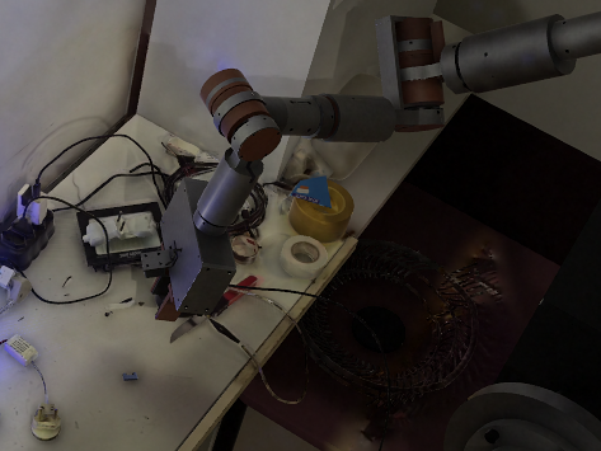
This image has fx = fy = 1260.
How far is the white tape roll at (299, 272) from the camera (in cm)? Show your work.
True size ~ 6.4 cm
Edge pixels: (282, 250), (325, 264)
Apparent size = sqrt((325 - 282)**2 + (264 - 250)**2) = 45 px
Depth = focal length * true size / apparent size = 1260 * 6.4 / 45 = 179.2 cm
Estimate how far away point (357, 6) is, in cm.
179.5
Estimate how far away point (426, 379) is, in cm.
198.1
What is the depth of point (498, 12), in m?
2.586
